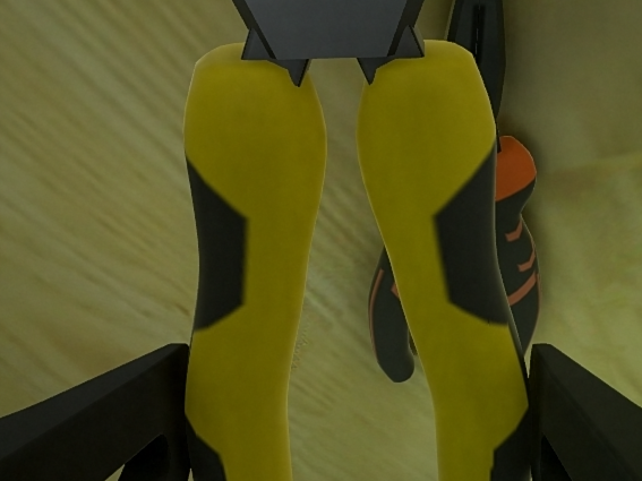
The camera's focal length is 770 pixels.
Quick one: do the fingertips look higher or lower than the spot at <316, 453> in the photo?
higher

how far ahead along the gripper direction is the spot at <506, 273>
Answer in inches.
5.1

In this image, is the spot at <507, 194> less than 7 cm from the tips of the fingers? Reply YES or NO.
NO

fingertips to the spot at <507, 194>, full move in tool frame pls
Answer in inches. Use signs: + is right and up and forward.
[1.4, -0.9, 4.9]

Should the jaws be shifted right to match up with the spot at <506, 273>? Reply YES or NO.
YES

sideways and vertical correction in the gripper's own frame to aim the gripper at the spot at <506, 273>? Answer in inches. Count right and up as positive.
[1.4, -2.1]

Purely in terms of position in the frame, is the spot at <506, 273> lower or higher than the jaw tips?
higher

